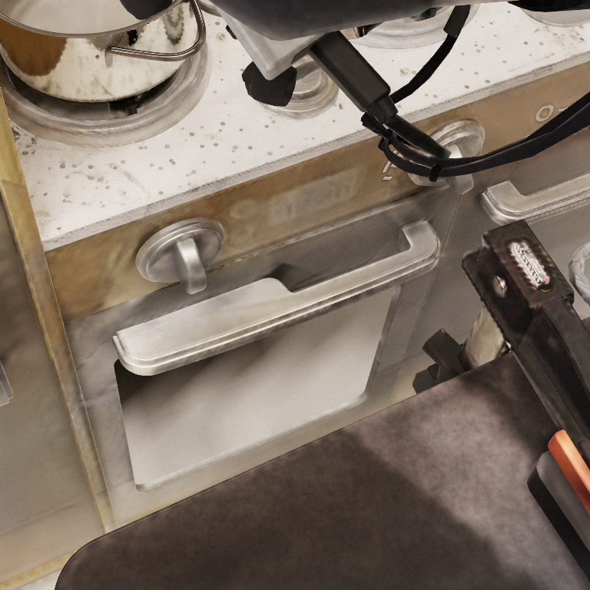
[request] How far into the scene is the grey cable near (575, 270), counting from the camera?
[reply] roughly 33.1 cm
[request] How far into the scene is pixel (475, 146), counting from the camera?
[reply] roughly 65.2 cm
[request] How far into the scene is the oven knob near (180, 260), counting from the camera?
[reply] roughly 58.5 cm
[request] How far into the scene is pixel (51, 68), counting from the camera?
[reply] roughly 53.6 cm
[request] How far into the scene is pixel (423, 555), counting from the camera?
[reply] roughly 31.7 cm
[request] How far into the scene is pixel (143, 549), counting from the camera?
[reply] roughly 31.2 cm
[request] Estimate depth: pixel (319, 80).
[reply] roughly 59.9 cm
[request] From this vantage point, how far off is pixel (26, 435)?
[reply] roughly 72.1 cm
